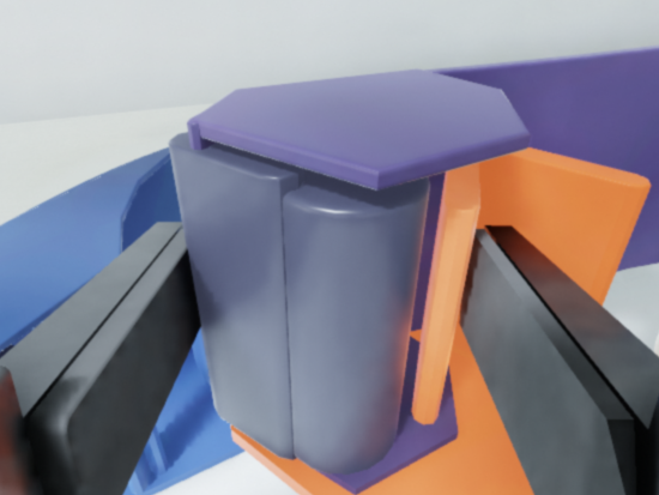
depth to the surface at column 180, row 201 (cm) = 6.5
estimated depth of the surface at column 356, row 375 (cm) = 6.5
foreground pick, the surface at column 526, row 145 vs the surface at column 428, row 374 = surface at column 526, row 145
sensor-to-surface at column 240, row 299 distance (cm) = 6.6
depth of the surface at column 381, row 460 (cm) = 7.9
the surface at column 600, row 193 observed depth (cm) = 7.0
